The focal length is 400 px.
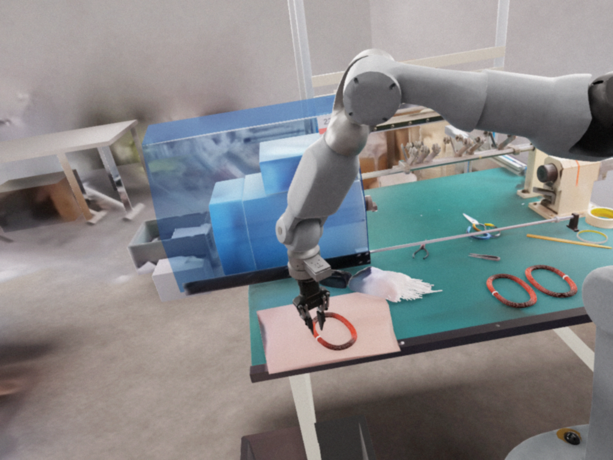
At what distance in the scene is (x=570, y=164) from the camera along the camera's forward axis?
132.3 centimetres

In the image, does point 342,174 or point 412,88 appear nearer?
point 412,88

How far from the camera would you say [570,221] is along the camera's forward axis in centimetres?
133.2

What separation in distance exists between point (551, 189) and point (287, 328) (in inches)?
41.39

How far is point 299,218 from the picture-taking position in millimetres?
819

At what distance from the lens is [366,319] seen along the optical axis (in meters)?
1.081

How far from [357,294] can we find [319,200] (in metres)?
0.502

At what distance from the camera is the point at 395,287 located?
1.136 m

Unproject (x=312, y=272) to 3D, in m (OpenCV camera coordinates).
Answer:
(0.012, 0.091, 0.855)

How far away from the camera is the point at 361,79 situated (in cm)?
57.9

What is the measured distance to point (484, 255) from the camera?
1262mm

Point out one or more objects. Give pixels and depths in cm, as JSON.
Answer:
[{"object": "red wire coil", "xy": [319, 339], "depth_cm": 102.7}, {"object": "pale pink sheet", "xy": [283, 330], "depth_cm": 108.8}, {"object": "long grey rod", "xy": [572, 220], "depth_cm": 131.9}, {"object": "tape roll", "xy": [603, 223], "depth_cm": 130.5}]

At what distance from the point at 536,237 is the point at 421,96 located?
0.958 m

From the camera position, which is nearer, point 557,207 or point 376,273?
point 376,273

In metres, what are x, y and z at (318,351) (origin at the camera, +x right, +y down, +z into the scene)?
(0.031, 0.306, 1.002)

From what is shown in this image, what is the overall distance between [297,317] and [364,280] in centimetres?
22.4

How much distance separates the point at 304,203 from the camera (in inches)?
30.05

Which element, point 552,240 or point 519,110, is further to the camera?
point 552,240
